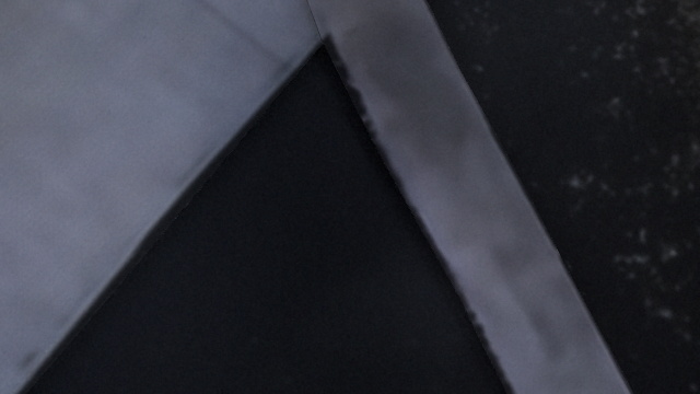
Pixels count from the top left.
Operator: what depth is the point at <561, 311> at
Robot: approx. 24.8 centimeters
Operator: Depth to the long grey strip @ <537, 352>, please.
Robot: approx. 24.5 centimeters
Operator: Range to the point at <111, 315>?
Robot: approx. 24.9 centimeters
